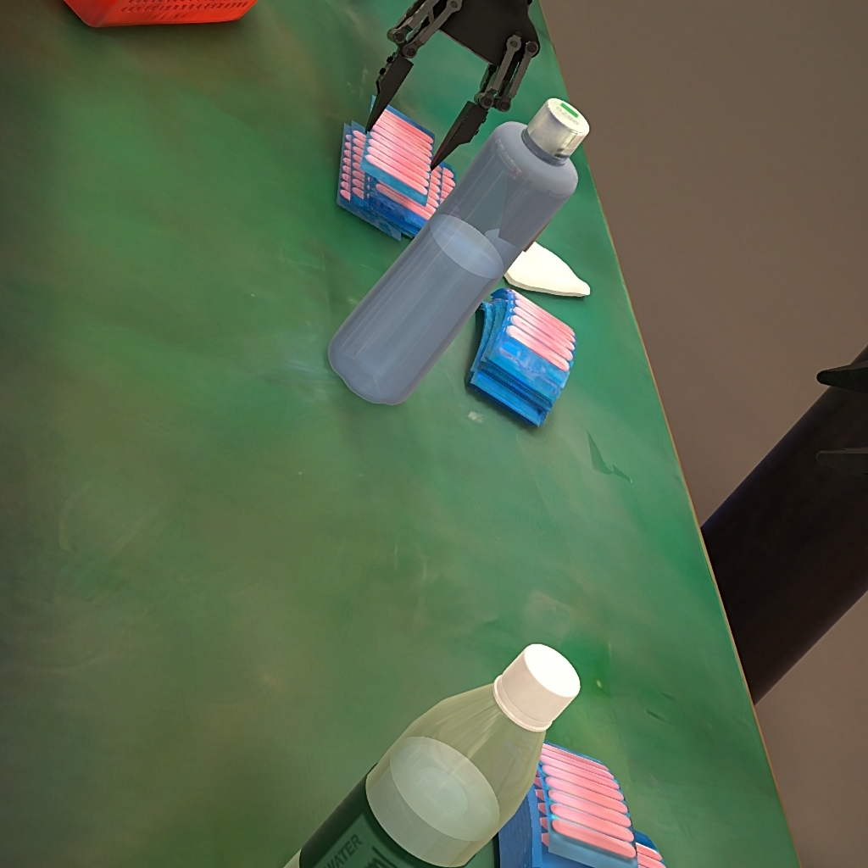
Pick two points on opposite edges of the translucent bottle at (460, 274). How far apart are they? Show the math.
Physical size ≈ 5.9 cm
Edge pixels: (414, 238), (487, 295)
Size in the image = √((487 - 414)² + (295 - 238)²) = 93 px
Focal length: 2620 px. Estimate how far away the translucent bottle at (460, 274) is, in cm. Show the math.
Depth = focal length · physical size / size in the image = 2620 · 5.9 / 93 = 166.2 cm
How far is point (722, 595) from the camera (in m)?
2.036
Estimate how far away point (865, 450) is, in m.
1.510
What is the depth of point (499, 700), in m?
1.155
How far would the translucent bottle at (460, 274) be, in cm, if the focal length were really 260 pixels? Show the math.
Depth = focal length · physical size / size in the image = 260 · 5.9 / 93 = 16.5 cm
